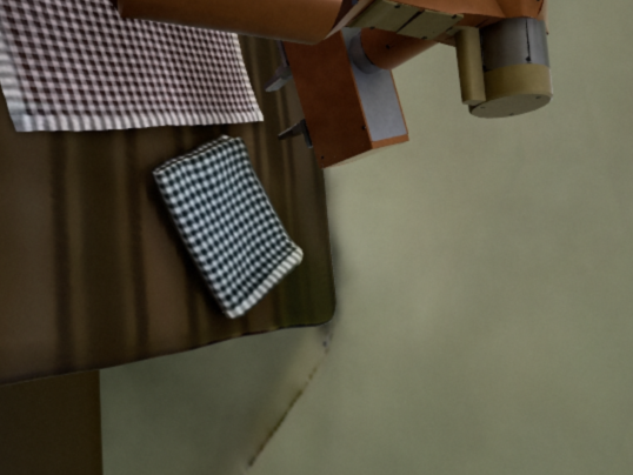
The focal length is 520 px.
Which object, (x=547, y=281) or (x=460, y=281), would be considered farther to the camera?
(x=460, y=281)

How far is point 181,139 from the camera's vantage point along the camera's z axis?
1.710 feet

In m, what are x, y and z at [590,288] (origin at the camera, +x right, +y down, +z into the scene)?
(0.298, 0.056, 0.555)

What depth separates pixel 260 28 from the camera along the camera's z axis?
24.0 cm

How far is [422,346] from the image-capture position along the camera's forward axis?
656mm

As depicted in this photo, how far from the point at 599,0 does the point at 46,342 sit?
2.128ft

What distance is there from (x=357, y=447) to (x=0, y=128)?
0.560m

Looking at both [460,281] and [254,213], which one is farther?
[460,281]

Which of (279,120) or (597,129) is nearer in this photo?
(597,129)

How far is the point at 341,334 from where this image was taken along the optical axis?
2.382 feet

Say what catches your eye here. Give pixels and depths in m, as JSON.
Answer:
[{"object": "folded checked towel", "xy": [228, 189], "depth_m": 0.533}]

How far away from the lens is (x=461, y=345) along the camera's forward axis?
2.062 feet

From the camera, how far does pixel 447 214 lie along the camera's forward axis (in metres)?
0.654

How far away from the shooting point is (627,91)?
0.552m

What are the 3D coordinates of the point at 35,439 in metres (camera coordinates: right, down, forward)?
(-0.298, 0.215, 0.555)

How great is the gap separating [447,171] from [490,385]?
0.880 feet

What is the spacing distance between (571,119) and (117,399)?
904 mm

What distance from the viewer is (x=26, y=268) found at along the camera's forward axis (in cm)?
37.0
